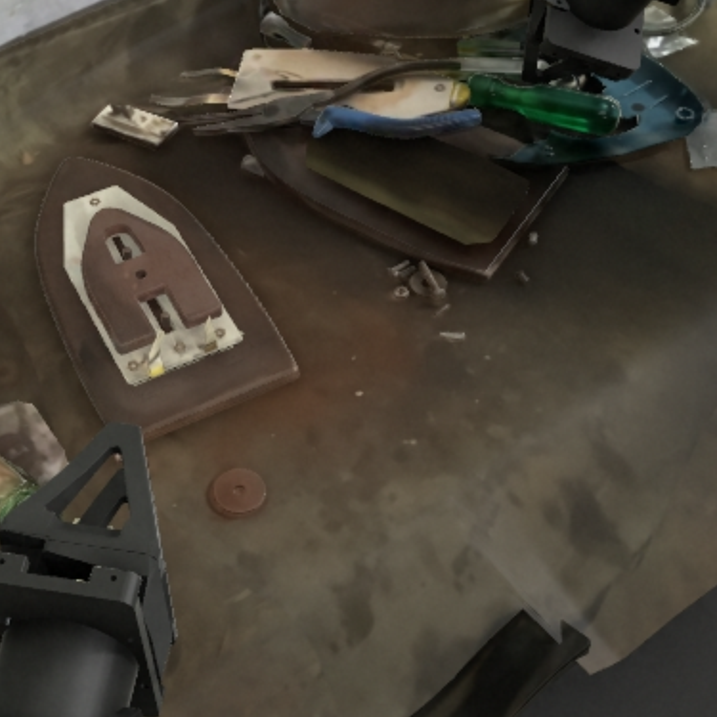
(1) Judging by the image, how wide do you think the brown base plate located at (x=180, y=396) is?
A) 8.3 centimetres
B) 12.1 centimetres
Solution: B
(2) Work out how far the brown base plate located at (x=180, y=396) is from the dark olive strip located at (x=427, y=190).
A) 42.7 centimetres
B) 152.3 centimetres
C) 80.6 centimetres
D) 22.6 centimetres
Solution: D
